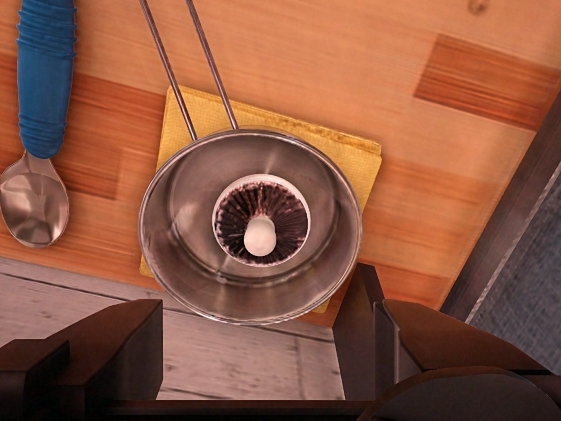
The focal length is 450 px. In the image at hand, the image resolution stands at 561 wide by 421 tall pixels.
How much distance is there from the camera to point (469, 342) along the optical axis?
0.257 feet

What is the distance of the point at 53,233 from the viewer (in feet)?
0.763

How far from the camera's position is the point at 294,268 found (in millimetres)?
244

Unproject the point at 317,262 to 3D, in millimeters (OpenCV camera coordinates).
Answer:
(20, 27, 237)

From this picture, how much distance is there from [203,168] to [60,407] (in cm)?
15.9

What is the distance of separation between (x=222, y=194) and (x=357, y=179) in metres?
0.068

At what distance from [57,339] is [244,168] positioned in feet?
0.494

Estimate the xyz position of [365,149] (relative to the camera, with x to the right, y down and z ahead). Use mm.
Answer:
(41, -30, 219)

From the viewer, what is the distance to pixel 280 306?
229 mm

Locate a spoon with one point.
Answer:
[43, 203]

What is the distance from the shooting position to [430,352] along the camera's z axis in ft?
0.240

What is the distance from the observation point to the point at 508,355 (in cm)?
7.2

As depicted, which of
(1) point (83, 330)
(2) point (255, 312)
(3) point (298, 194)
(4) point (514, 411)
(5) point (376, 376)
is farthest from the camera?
(2) point (255, 312)

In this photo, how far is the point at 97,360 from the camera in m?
0.073

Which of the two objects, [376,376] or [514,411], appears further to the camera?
[376,376]

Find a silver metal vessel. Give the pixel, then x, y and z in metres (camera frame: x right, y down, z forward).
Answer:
[266, 292], at (-0.007, 0.044, 0.240)

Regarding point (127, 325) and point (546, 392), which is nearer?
point (546, 392)

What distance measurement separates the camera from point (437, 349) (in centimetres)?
7.4
